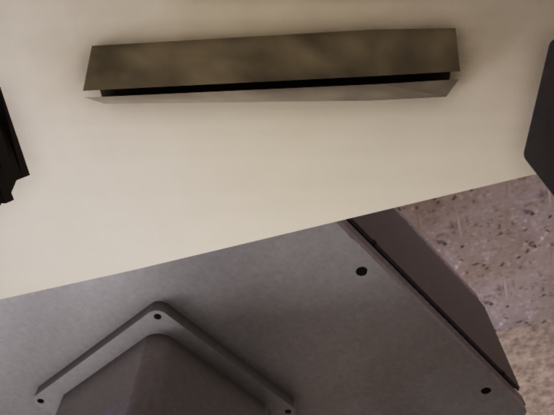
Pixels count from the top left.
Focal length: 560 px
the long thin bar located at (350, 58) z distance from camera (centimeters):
9.6
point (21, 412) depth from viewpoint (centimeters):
56.9
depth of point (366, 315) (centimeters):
49.1
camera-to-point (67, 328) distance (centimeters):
50.2
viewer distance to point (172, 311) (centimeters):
48.3
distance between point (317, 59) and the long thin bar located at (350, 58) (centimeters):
0.6
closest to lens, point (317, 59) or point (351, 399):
point (317, 59)
